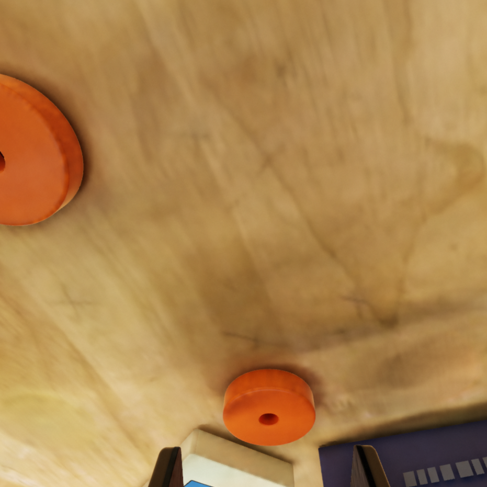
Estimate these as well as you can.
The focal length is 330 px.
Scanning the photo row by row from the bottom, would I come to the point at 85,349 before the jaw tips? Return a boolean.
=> False
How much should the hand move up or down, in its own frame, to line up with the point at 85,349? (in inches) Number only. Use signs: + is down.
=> -1.2
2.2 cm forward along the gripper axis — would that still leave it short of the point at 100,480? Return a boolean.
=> True
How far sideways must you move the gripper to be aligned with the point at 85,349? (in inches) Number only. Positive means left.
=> +2.7
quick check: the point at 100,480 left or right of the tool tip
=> left
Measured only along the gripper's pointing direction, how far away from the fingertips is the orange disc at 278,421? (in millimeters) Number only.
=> 14
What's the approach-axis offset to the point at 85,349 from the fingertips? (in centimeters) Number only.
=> 1.7
